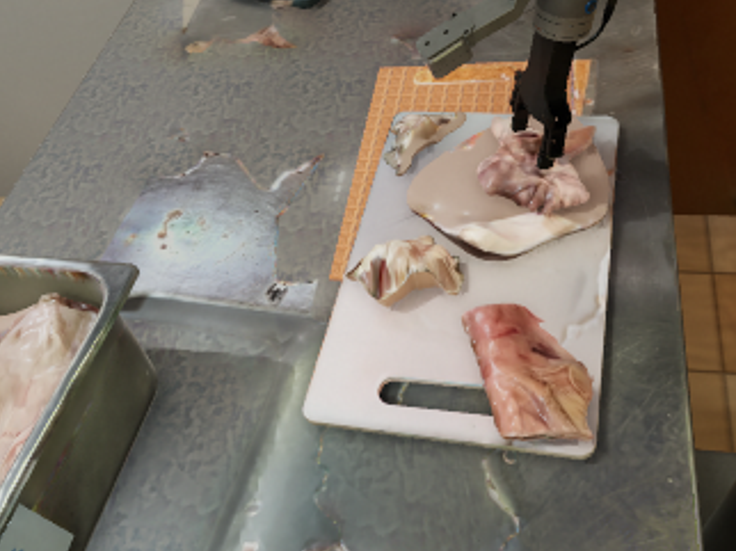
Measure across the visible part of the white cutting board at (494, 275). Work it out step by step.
Physical size ≈ 28.7 cm
Edges: (349, 257), (607, 290)
Size in pixels = sqrt((607 - 349)^2 + (290 - 257)^2) = 260 px
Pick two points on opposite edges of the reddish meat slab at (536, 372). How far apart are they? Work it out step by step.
Physical size ≈ 9.4 cm
Edges: (484, 389), (575, 360)
Size in pixels = sqrt((575 - 484)^2 + (389 - 360)^2) = 96 px
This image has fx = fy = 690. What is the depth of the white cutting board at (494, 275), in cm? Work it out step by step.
Distance from the camera = focal length * physical size / size in pixels = 690 * 28.7 / 260 = 76.2 cm
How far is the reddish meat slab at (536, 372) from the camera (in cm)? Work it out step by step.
Distance from the camera = focal length * physical size / size in pixels = 690 * 9.4 / 96 = 67.6 cm
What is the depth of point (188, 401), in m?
0.723
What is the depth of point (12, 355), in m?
0.632
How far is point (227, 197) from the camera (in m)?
0.893
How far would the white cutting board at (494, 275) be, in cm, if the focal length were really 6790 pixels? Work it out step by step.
Distance from the camera = focal length * physical size / size in pixels = 6790 * 28.7 / 260 = 749.5 cm
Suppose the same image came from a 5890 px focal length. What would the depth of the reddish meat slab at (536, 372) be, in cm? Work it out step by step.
Distance from the camera = focal length * physical size / size in pixels = 5890 * 9.4 / 96 = 576.7 cm
